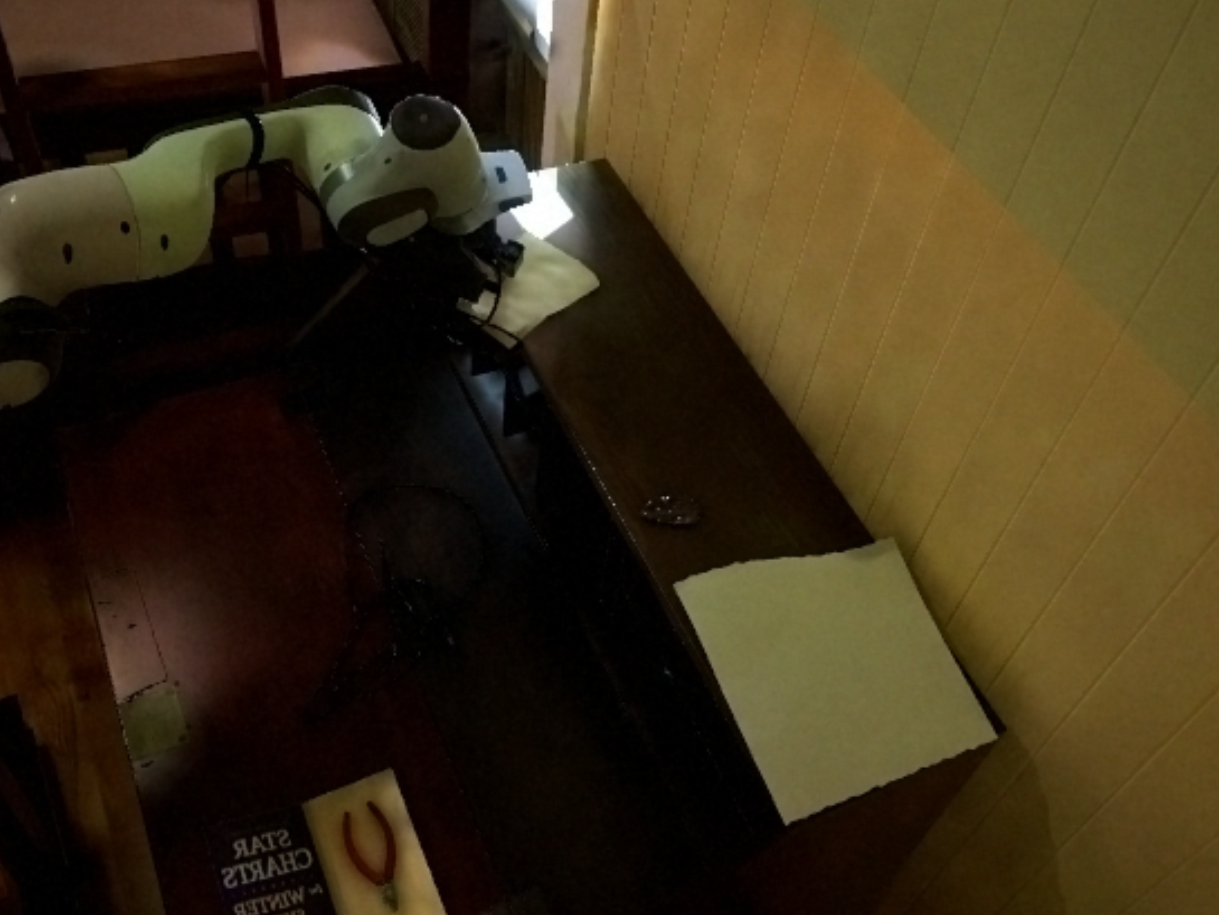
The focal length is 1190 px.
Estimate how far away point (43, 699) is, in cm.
222.9
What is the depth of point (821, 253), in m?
1.37
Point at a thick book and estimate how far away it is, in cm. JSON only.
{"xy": [271, 900], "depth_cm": 123.9}
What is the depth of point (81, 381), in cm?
229.6
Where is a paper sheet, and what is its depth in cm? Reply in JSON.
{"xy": [871, 665], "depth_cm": 127.4}
